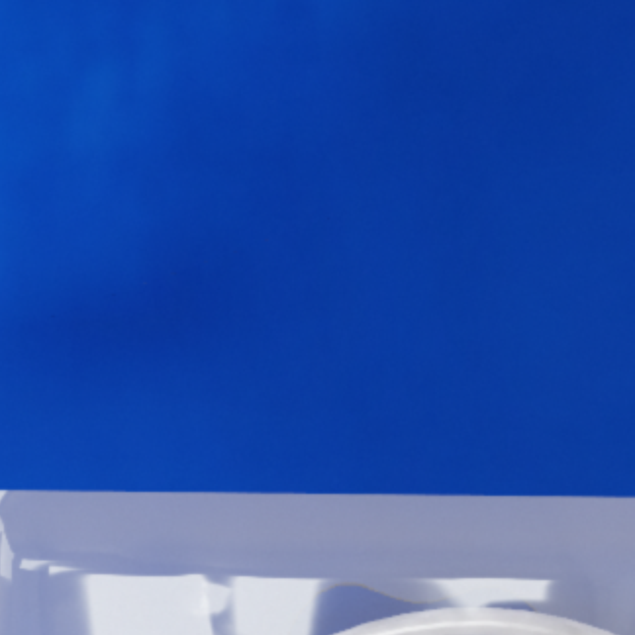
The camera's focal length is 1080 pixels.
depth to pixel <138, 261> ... 9.0 cm.
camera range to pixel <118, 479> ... 8.8 cm.
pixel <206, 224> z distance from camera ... 8.9 cm.
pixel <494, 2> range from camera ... 8.8 cm.
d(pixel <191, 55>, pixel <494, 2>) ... 2.6 cm.
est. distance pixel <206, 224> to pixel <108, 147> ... 1.1 cm.
